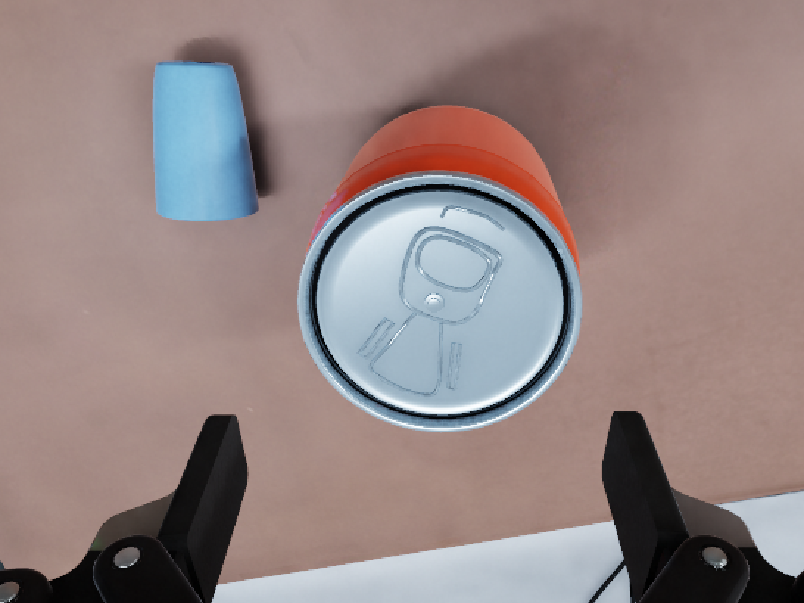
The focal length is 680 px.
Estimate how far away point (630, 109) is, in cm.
53.6
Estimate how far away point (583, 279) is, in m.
0.61
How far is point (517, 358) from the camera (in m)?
0.42
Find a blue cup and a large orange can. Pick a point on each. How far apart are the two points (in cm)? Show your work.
Blue cup: at (218, 171), depth ~ 50.8 cm
Large orange can: at (436, 264), depth ~ 39.0 cm
Offset across the image ~ 18.3 cm
Depth offset = 50.8 - 39.0 = 11.8 cm
Straight-line distance = sqrt(offset across the image**2 + depth offset**2) = sqrt(18.3**2 + 11.8**2) = 21.8 cm
